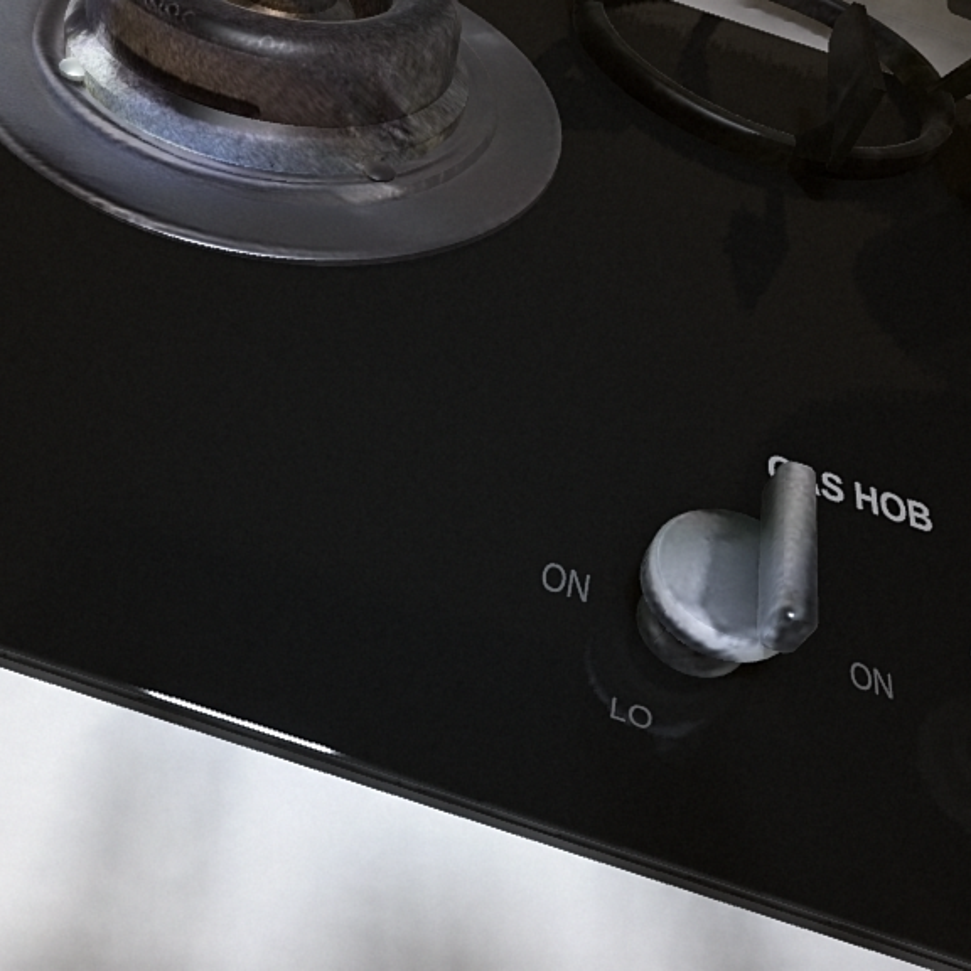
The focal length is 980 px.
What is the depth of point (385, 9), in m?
0.337
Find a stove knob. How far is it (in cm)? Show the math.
Pixel: (698, 590)
Edges: (641, 569), (817, 569)
Size in pixels = 817 - 641 = 176 px
True size ~ 3.6 cm
Distance from the camera = focal length * true size / size in pixels = 980 * 3.6 / 176 = 20.0 cm
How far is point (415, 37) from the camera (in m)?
0.301
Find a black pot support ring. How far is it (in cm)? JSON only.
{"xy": [850, 64], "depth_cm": 34.9}
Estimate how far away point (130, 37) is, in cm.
29.1
